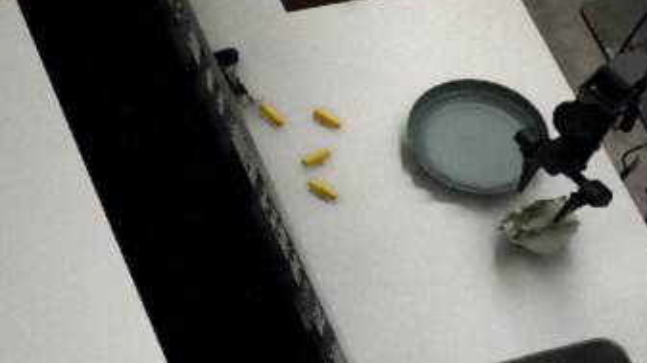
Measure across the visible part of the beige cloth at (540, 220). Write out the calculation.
Physical size ≈ 9.5 cm
Edge pixels: (525, 205), (564, 244)
Apparent size = √((564 − 525)² + (244 − 205)²) = 55 px
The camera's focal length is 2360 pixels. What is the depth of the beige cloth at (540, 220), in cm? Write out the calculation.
Depth = focal length × physical size ÷ apparent size = 2360 × 9.5 ÷ 55 = 407.6 cm
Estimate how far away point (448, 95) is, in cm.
412.3
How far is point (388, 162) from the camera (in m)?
4.027
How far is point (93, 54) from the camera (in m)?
5.178
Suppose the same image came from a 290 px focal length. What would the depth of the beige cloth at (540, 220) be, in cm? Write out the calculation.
Depth = focal length × physical size ÷ apparent size = 290 × 9.5 ÷ 55 = 50.1 cm
